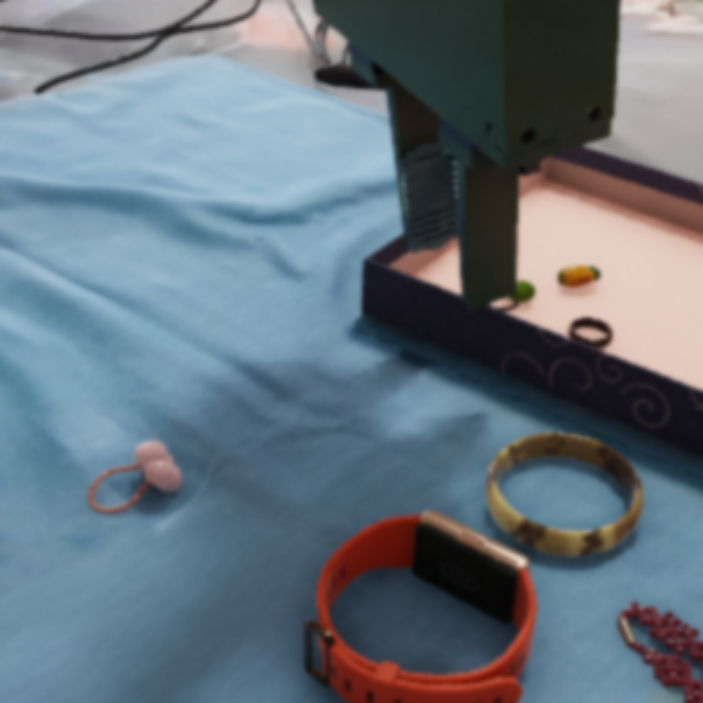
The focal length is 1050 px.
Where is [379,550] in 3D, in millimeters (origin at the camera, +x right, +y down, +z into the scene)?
(10, 70, 370)

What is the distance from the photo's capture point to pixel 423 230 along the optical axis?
46.7cm

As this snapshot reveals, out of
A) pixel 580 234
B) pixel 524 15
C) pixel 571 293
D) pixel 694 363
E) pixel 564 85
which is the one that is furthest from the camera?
pixel 580 234

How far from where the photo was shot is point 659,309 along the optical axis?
20.55 inches

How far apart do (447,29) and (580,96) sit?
0.158 feet

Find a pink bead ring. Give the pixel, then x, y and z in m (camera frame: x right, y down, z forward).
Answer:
(145, 456), at (-0.075, 0.039, 0.403)

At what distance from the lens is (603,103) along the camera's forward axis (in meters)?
0.34

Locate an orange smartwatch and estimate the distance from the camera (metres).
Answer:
[507, 599], 0.348 metres

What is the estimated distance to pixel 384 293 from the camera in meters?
0.50

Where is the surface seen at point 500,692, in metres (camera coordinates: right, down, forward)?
(0.045, 0.104, 0.313)

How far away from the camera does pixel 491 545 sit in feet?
1.15

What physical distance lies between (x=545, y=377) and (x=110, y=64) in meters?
0.63

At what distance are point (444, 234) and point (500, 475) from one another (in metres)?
0.12

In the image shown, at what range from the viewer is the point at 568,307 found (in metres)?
0.52

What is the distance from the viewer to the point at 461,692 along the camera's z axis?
0.31m

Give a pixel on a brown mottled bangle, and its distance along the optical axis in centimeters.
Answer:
(540,533), 38.0 centimeters

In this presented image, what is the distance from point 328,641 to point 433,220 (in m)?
0.21

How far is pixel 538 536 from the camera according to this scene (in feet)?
1.25

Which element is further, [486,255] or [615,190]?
[615,190]
